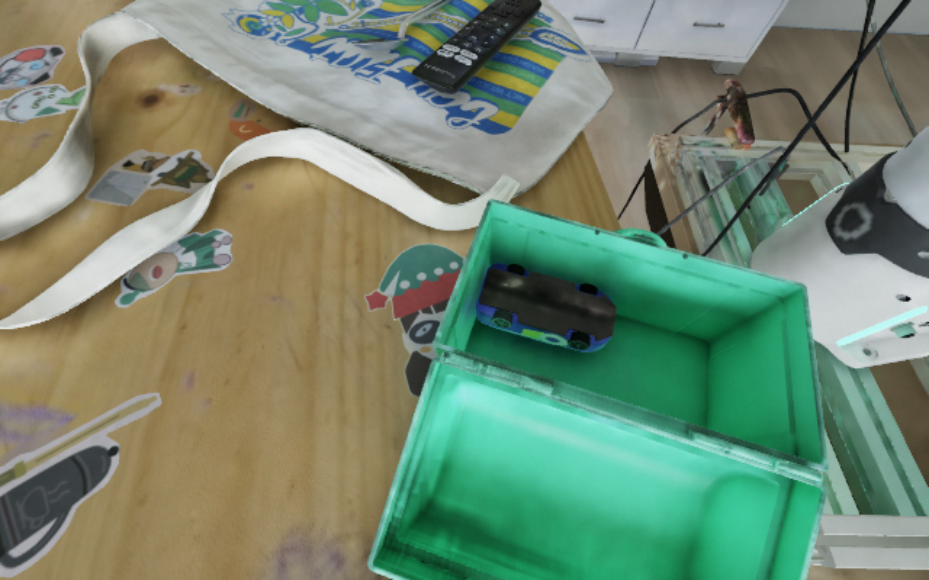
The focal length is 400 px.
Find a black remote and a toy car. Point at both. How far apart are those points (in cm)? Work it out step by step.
Black remote: pixel (489, 29), depth ≈ 32.4 cm
Toy car: pixel (537, 296), depth ≈ 20.1 cm
Gap in the image plane ≈ 21.3 cm
Depth gap = 32.4 − 20.1 = 12.3 cm
Distance = √(gap in the image plane² + depth gap²) = √(21.3² + 12.3²) = 24.6 cm
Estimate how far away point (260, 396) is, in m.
0.20
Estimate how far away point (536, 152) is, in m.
0.28
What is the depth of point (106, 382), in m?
0.20
